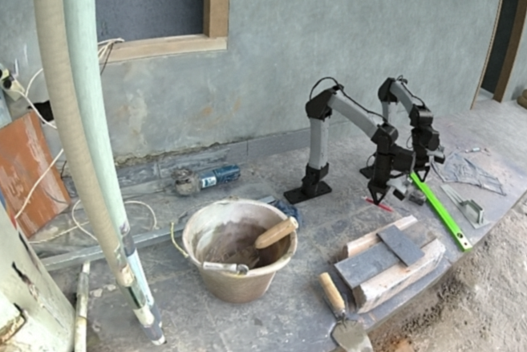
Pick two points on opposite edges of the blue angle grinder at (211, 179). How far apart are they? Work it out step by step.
True span ≈ 26.7 cm
Edges: (174, 182), (240, 177)
Span in pixels = √((240 - 174)² + (182 - 177)²) = 66 px
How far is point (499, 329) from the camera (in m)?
0.70
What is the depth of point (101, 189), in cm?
40.5
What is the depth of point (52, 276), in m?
0.73
